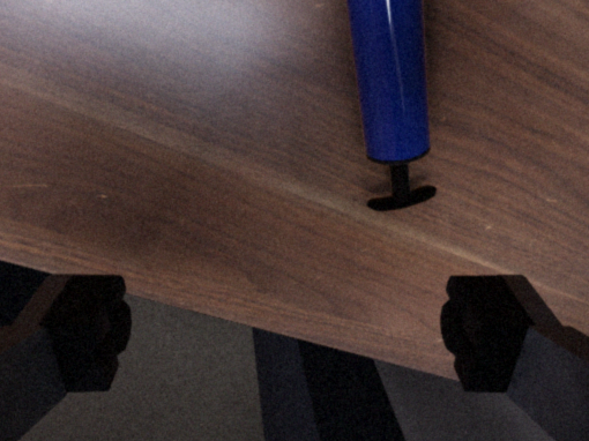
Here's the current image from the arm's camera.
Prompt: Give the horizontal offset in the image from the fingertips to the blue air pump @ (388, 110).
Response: 5.3 centimetres right

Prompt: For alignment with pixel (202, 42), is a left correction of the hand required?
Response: yes

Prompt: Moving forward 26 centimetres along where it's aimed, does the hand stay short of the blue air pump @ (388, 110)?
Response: no

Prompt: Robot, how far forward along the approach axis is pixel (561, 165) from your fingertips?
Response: 19.7 centimetres

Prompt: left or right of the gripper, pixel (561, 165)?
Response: right

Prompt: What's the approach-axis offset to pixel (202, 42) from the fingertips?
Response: 16.5 centimetres

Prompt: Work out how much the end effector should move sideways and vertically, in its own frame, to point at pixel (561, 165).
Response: 18.4 centimetres right, then 5.7 centimetres down

